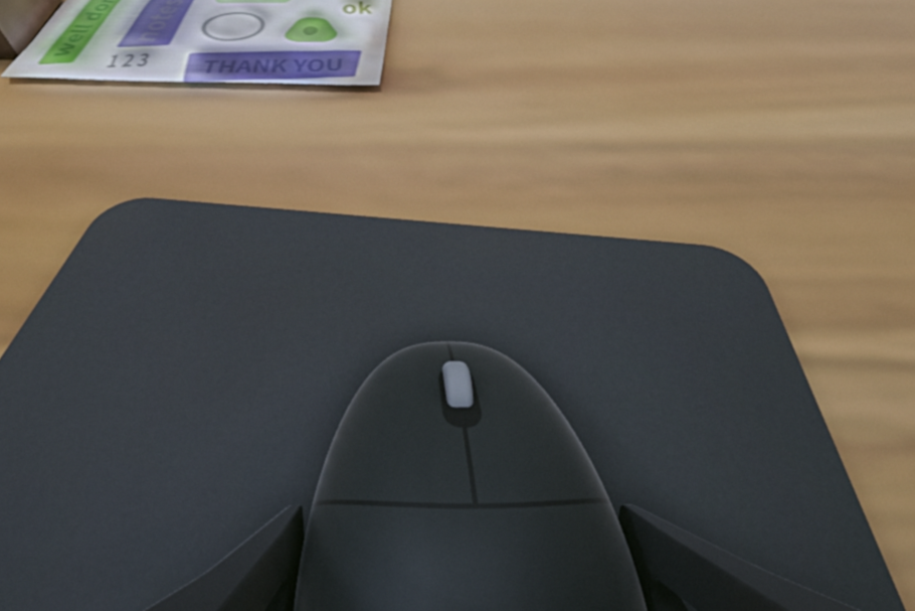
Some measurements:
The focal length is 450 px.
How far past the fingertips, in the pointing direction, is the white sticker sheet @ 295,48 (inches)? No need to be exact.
7 inches

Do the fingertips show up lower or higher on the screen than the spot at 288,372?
lower

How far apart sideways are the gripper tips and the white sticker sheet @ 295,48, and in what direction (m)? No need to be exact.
left 0.07 meters

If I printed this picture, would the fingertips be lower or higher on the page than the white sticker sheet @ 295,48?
lower

